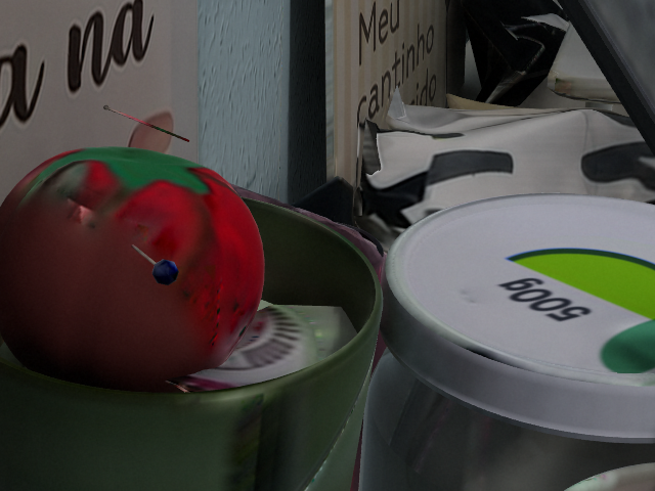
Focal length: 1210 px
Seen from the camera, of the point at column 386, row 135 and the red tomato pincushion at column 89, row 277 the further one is the point at column 386, row 135.
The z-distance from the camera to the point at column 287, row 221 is 10.0 inches.
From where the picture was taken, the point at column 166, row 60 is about 13.8 inches away.
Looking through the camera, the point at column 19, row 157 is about 11.0 inches away.
